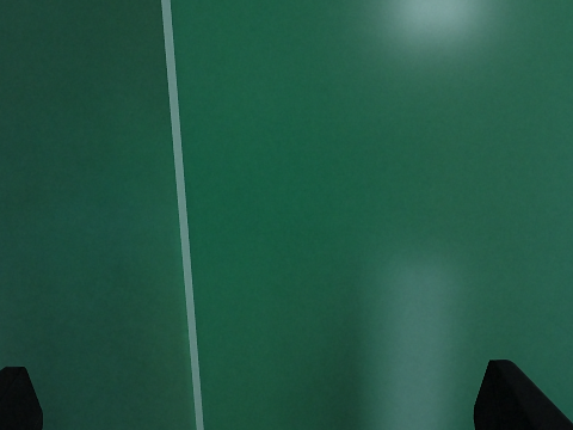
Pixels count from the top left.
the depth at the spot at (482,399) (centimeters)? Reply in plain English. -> The depth of the spot at (482,399) is 10.1cm.
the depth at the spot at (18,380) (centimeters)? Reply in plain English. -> The depth of the spot at (18,380) is 9.7cm.
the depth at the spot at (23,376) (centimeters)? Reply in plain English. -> The depth of the spot at (23,376) is 9.9cm.
